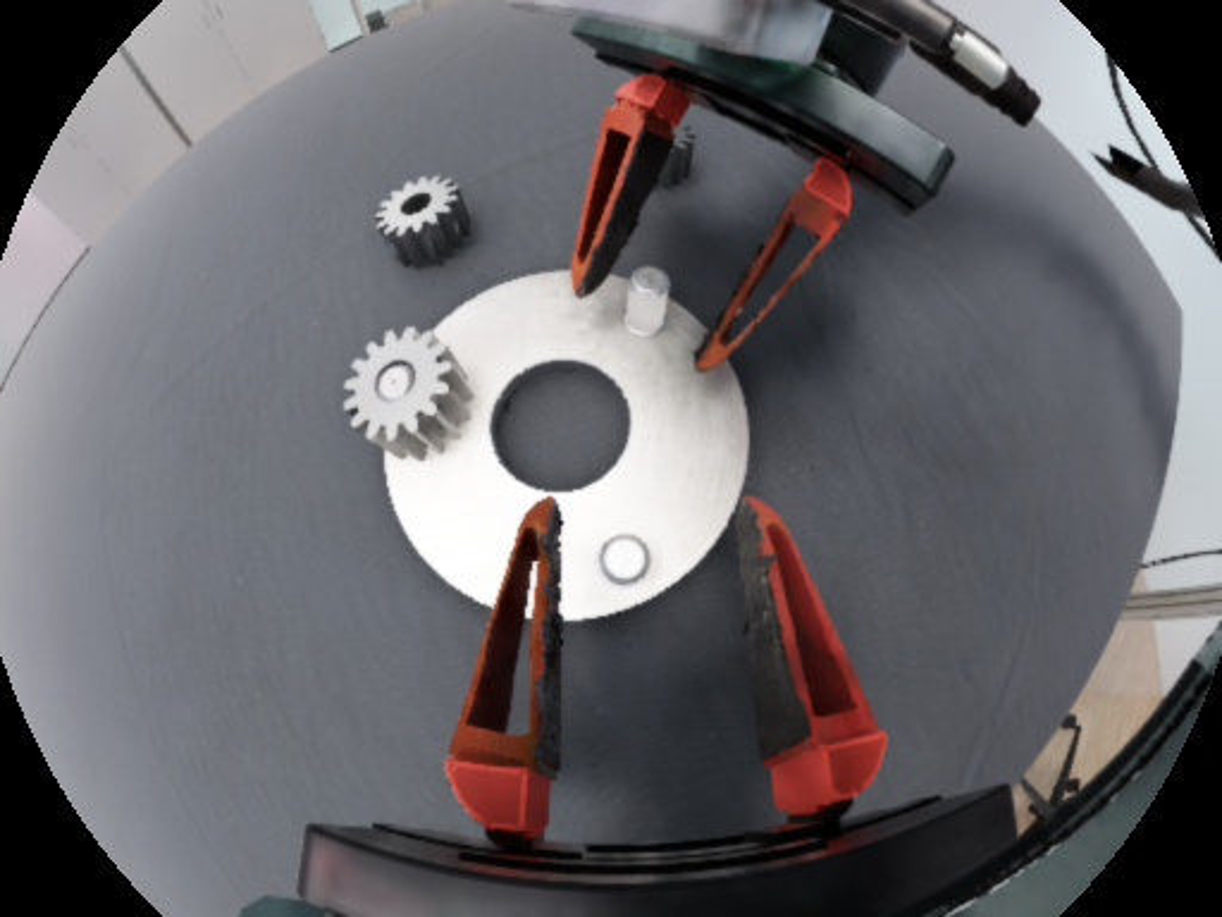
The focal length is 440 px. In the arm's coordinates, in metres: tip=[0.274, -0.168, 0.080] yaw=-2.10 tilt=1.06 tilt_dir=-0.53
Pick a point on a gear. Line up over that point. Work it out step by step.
Gear: pixel (421, 354)
Going straight down, the gripper lands at: (640, 530)
Gap right in the picture ≈ -0.073 m
Gap up in the picture ≈ 0.053 m
Picture right, in the arm's axes = (cos(yaw), sin(yaw)) = (cos(-2.10), sin(-2.10)) = (-0.505, -0.863)
Picture up, in the arm's axes = (-sin(yaw), cos(yaw)) = (0.863, -0.505)
Move = gap right * picture right + gap up * picture up = -0.073 * (-0.505, -0.863) + 0.053 * (0.863, -0.505) = (0.083, 0.036) m
New position = tip + move = (0.274, -0.168) + (0.083, 0.036) = (0.357, -0.132) m
Length of the move = sqrt(0.083^2 + 0.036^2) = 0.090 m
Lined up before moving (within 0.02 m)? 0.090 >= 0.02, so no
